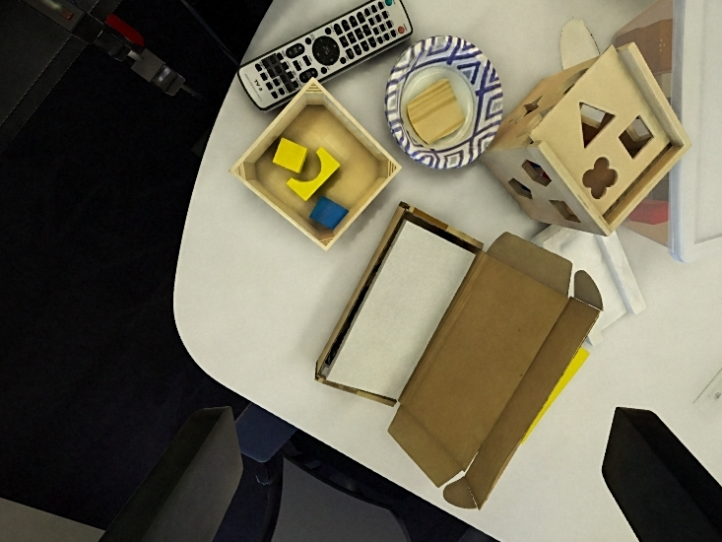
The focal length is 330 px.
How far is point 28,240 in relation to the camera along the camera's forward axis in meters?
1.124

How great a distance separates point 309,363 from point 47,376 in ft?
4.005

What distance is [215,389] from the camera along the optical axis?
1.334 meters

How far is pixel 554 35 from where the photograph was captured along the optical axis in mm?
391

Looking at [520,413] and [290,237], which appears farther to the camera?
[290,237]

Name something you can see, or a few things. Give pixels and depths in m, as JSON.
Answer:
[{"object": "remote control", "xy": [370, 39], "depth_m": 0.358}, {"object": "white rectangular slab", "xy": [386, 305], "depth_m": 0.426}, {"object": "blue patterned paper bowl", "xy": [458, 55], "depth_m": 0.365}, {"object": "wooden shape sorter cube", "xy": [620, 174], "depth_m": 0.324}]

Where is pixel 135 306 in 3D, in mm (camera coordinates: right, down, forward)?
(-724, 107, 1214)

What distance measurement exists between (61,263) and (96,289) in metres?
0.117

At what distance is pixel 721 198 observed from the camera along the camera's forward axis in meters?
0.359

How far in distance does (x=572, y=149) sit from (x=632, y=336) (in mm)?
440

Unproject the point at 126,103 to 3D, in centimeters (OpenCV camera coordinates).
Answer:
(-67.2, -50.1, 103.0)

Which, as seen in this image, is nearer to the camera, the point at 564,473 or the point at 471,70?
the point at 471,70

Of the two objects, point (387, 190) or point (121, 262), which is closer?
point (387, 190)

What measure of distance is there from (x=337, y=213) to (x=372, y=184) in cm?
6.1

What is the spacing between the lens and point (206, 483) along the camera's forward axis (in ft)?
0.241

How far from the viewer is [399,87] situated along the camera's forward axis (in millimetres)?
371

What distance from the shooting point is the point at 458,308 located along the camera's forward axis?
44.0cm

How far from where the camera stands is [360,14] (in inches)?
13.77
